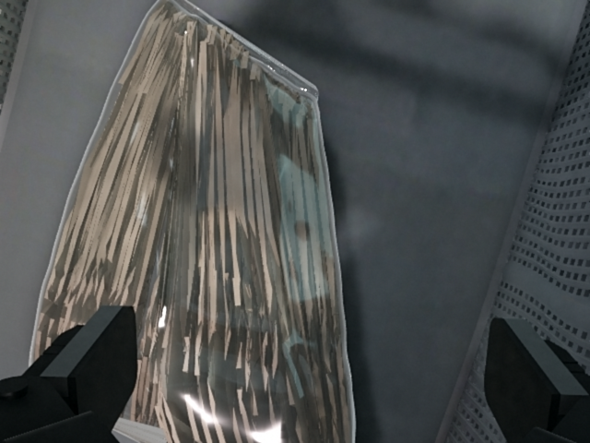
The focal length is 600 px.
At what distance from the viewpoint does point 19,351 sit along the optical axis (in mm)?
312

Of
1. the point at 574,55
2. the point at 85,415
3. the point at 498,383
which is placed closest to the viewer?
the point at 85,415

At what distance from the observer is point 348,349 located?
30.7cm

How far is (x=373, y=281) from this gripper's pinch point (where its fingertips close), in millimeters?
158

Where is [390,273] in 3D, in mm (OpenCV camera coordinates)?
(48, 26, 305)

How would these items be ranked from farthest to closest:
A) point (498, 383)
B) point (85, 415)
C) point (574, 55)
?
point (574, 55), point (498, 383), point (85, 415)

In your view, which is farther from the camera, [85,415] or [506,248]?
[506,248]

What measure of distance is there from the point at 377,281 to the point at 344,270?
18mm

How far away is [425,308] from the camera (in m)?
0.306

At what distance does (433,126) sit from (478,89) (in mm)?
29

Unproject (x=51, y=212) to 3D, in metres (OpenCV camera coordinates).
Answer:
(-0.125, -0.004, 0.309)

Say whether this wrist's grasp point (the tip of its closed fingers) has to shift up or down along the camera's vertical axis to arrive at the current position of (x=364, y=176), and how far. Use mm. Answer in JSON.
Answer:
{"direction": "up", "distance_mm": 52}

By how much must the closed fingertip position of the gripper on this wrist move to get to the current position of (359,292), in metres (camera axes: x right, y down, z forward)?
(0.029, 0.007, 0.154)

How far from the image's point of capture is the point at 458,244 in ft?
0.998

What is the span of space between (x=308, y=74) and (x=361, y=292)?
0.113 meters

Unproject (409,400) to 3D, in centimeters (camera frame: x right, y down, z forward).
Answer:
(5.9, 9.1, 30.8)

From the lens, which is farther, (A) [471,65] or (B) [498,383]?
(A) [471,65]

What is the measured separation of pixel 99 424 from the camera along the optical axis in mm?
85

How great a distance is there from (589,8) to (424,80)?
0.280 ft

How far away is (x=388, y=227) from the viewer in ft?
0.999

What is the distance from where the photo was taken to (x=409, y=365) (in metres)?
0.307

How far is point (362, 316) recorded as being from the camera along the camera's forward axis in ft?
1.006

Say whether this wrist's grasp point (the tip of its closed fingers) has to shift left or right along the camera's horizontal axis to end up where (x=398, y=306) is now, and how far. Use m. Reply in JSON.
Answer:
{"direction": "right", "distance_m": 0.049}

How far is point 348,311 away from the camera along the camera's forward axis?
0.307 meters

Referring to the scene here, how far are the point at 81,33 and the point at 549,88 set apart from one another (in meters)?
0.236

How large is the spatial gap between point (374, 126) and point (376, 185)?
0.029 meters

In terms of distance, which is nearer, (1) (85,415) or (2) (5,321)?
(1) (85,415)
